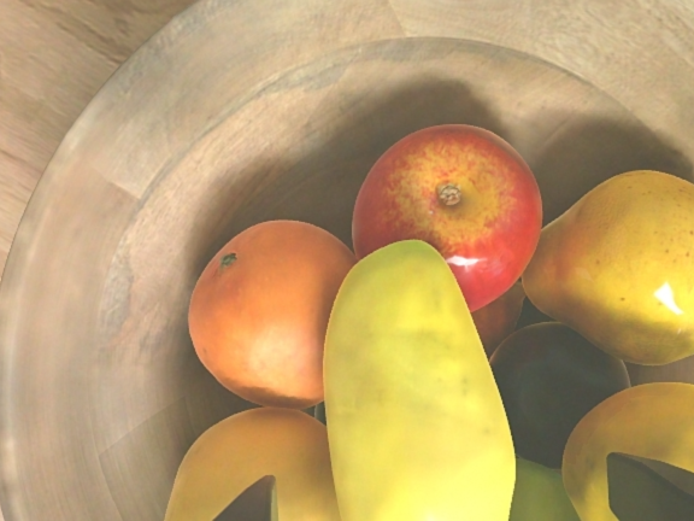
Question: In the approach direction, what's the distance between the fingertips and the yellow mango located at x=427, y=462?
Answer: 2.0 cm

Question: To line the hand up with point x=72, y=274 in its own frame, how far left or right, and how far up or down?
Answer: 12.1 cm to the left, 5.3 cm up

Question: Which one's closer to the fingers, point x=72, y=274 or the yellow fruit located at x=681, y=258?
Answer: The yellow fruit located at x=681, y=258

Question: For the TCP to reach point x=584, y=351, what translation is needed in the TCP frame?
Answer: 7.8 cm to the right, 2.1 cm up, 9.4 cm forward

